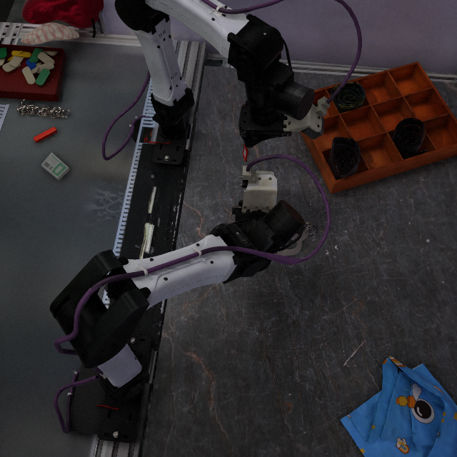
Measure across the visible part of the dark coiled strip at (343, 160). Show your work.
Actual size ≈ 9.6 cm
Opposite edges: (340, 179), (348, 138)
Size in pixels = √((348 − 340)² + (179 − 138)²) = 42 px
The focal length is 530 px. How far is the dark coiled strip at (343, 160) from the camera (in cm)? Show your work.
Distance from the camera = focal length × actual size / size in pixels = 530 × 9.6 / 42 = 121.1 cm
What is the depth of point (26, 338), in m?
1.070
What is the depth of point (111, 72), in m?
1.382
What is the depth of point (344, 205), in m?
1.202
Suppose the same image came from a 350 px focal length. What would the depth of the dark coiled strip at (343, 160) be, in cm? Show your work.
Distance from the camera = focal length × actual size / size in pixels = 350 × 9.6 / 42 = 80.0 cm
